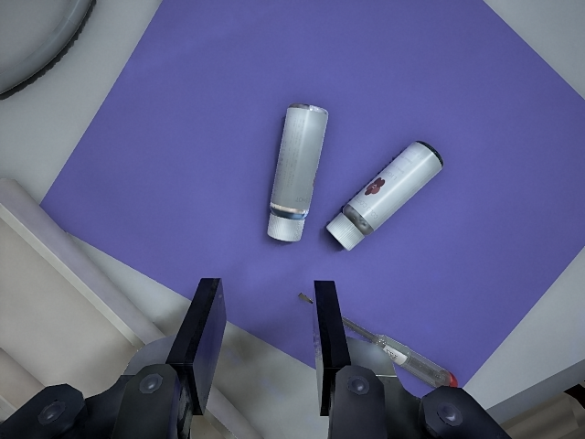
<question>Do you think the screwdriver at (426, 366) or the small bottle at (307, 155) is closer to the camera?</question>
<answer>Closer: the small bottle</answer>
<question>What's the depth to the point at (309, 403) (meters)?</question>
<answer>0.242 meters from the camera.</answer>
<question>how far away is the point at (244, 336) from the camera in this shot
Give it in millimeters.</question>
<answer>The point at (244, 336) sits about 224 millimeters away.</answer>
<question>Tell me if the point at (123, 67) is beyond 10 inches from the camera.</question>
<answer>No.</answer>
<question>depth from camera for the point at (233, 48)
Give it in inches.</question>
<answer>Maybe 7.2 inches.</answer>
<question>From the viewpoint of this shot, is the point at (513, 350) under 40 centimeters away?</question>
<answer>Yes.</answer>
